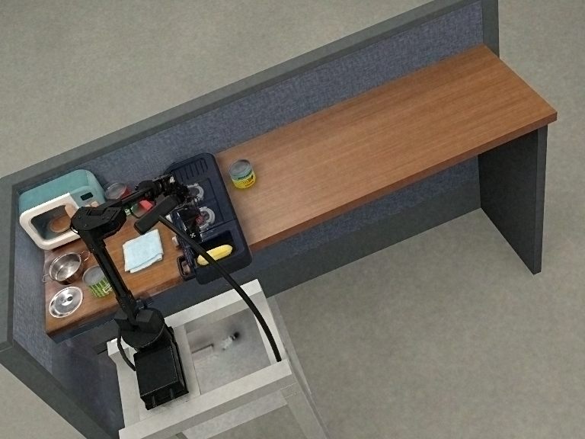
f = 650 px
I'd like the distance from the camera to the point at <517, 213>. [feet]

7.0

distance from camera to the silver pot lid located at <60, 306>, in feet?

5.5

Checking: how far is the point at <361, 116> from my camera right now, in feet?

6.2

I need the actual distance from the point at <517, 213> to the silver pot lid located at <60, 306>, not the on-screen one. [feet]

4.7

